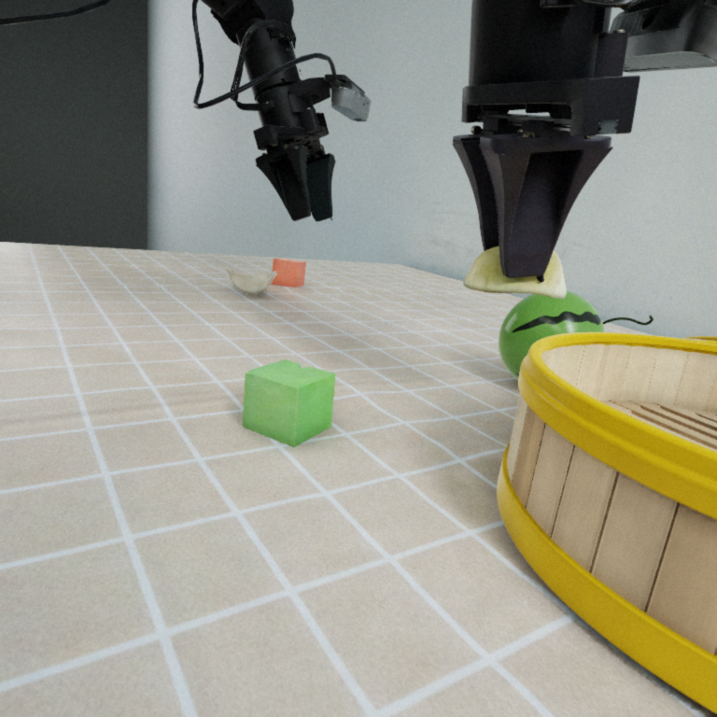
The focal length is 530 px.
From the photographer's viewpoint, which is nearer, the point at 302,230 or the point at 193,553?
the point at 193,553

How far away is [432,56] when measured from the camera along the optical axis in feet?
3.378

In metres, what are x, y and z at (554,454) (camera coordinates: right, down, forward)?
(0.068, 0.033, 0.184)

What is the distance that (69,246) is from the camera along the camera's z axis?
2.731 ft

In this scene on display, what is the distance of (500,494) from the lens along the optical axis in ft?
0.738

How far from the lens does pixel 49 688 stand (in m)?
0.127

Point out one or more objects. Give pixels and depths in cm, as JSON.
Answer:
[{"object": "green block", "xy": [302, 410], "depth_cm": 26.2}, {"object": "orange block", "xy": [288, 274], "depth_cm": 70.3}, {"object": "white dumpling", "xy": [252, 288], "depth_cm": 61.6}]

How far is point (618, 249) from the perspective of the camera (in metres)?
0.718

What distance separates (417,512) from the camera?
22.0 centimetres

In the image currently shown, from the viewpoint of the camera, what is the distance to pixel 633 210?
2.289 ft

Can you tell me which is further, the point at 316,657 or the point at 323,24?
the point at 323,24

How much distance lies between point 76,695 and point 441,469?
0.173 meters

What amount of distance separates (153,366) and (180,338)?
2.86 inches

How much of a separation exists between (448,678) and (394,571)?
0.139 feet

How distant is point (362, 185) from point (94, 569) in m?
1.210

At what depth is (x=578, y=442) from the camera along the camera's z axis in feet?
0.558

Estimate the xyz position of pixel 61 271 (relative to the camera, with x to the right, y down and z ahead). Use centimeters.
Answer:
(-35.5, -10.4, 63.3)

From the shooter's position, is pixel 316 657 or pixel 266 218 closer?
pixel 316 657
